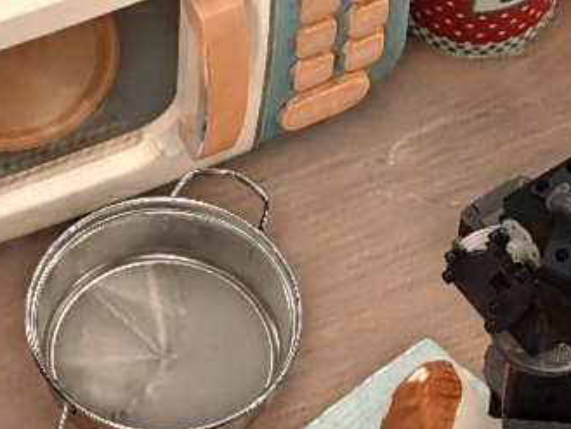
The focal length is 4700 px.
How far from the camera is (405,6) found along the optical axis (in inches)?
68.96

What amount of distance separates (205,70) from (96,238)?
90 mm

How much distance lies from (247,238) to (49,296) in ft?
0.248

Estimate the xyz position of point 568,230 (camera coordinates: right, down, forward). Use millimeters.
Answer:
(88, 5, 1467)

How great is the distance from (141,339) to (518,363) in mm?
224

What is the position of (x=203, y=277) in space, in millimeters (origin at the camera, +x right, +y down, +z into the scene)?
(-30, 23, 1755)

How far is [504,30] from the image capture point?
5.907ft

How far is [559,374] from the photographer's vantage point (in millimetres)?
1559

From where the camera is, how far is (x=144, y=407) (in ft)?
5.659

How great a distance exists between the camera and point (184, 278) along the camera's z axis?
175.4 centimetres

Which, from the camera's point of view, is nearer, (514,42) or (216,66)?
(216,66)

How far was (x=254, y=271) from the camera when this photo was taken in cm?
174.3

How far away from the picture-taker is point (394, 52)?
177.6 cm

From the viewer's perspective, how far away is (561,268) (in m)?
1.448

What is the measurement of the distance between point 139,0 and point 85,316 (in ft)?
0.459
